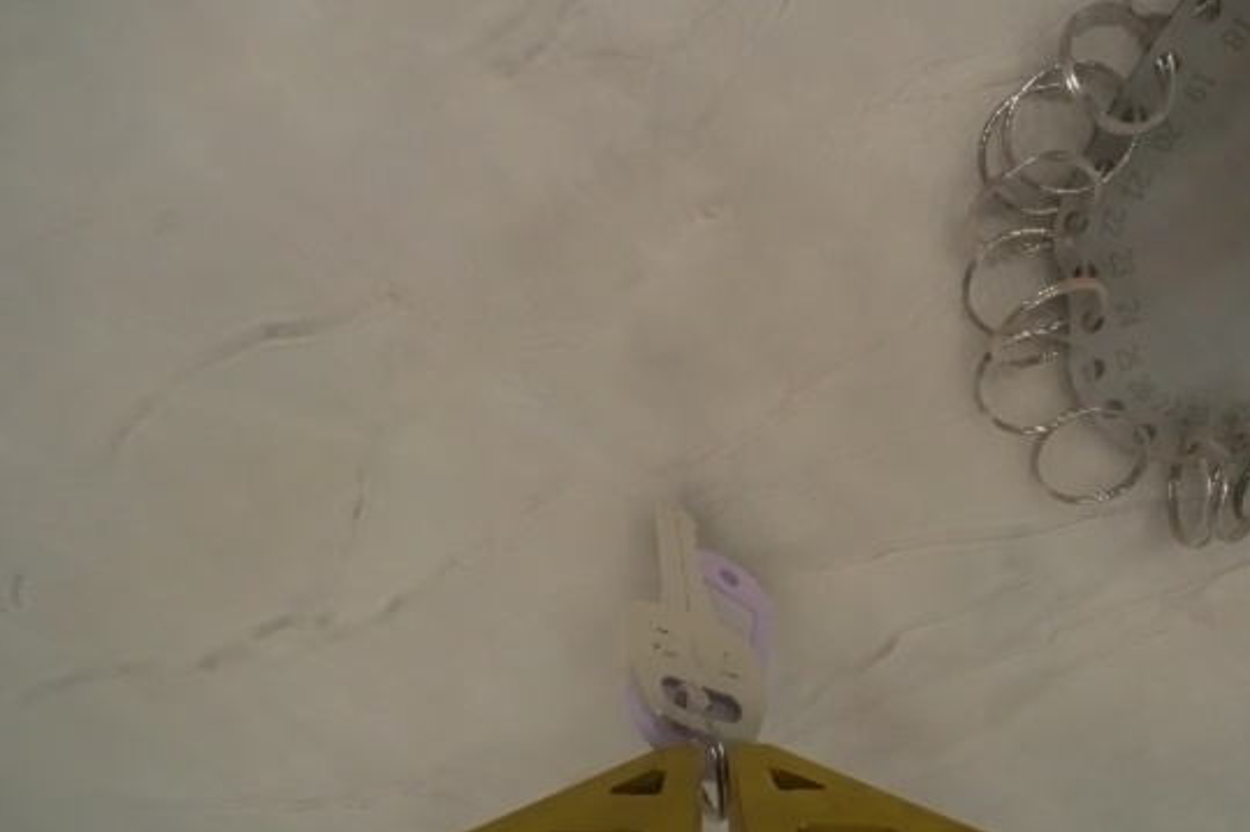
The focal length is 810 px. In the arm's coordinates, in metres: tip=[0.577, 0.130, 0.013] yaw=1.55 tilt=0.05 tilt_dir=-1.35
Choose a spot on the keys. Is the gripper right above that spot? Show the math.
Keys: pixel (689, 647)
Spot straight below the gripper: (732, 490)
Error right in the image ≈ -0.005 m
Error up in the image ≈ 0.001 m
Image right, in the arm's axes = (cos(yaw), sin(yaw)) = (cos(1.55), sin(1.55)) = (0.021, 1.000)
Image up, in the arm's axes = (-sin(yaw), cos(yaw)) = (-1.000, 0.021)
Move = error right × image right + error up × image up = -0.005 × (0.021, 1.000) + 0.001 × (-1.000, 0.021) = (-0.001, -0.005) m
New position = tip + move = (0.577, 0.130) + (-0.001, -0.005) = (0.576, 0.125) m
Length of the move = √((-0.001)² + (-0.005)²) = 0.005 m
Lined up (within 0.02 m)? 0.005 < 0.02, so yes
